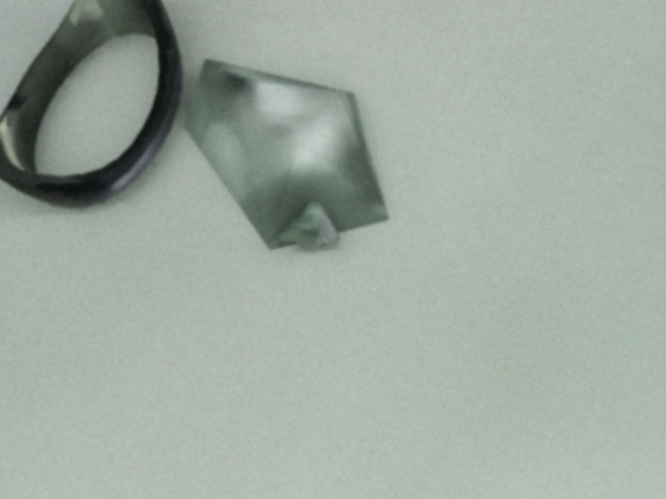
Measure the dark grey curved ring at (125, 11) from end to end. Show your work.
Actual size ≈ 16.3 cm
Endpoints: (36, 198), (163, 3)
Apparent size = √((163 - 36)² + (198 - 3)²) = 233 px
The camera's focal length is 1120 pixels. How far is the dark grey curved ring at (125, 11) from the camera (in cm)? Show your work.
Depth = focal length × actual size / apparent size = 1120 × 16.3 / 233 = 78.4 cm
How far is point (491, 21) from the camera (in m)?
0.828
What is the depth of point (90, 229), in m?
0.826
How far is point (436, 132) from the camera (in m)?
0.807
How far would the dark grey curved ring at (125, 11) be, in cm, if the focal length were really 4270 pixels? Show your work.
Depth = focal length × actual size / apparent size = 4270 × 16.3 / 233 = 298.7 cm
